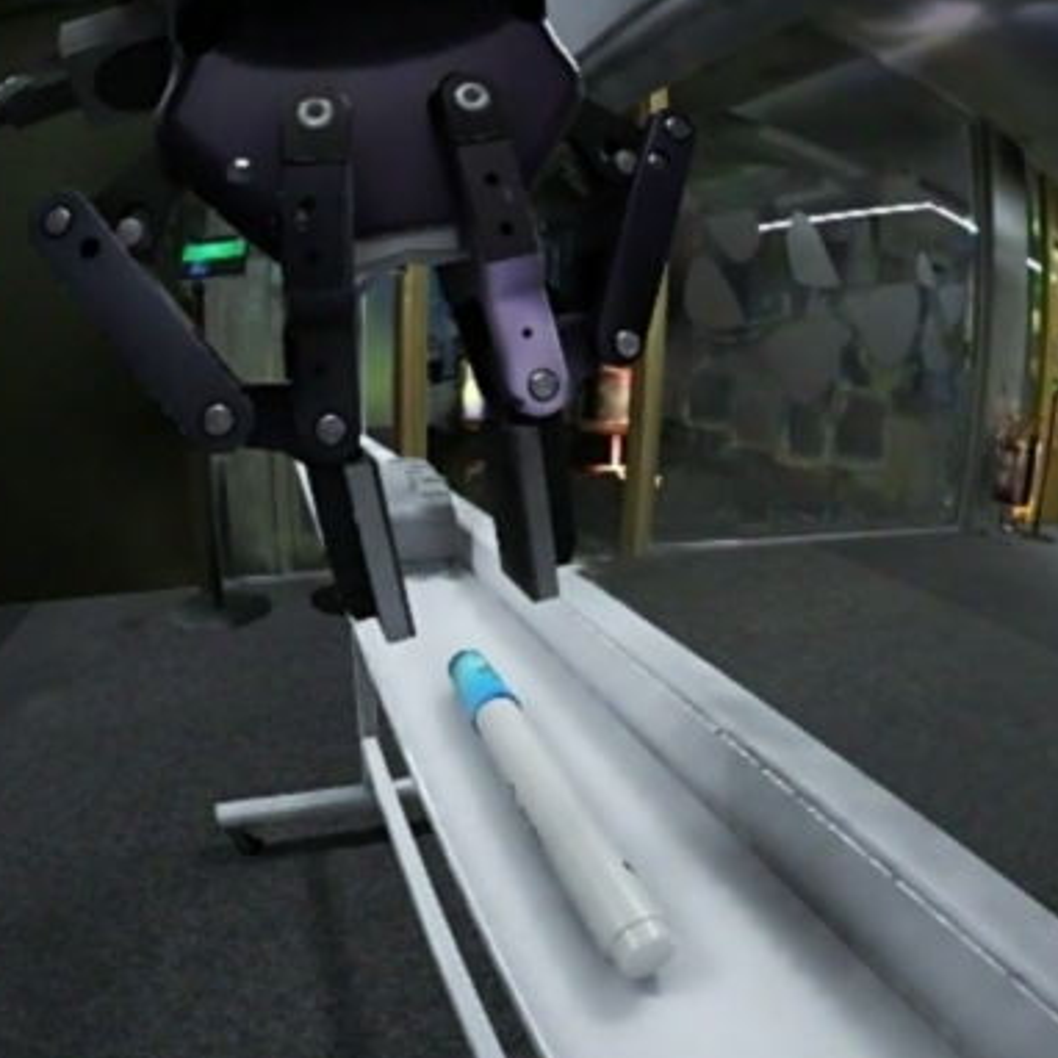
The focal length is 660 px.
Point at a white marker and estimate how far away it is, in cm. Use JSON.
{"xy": [524, 771], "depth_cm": 16.4}
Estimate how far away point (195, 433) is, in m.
0.104
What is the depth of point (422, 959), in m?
0.833
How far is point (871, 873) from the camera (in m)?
0.113
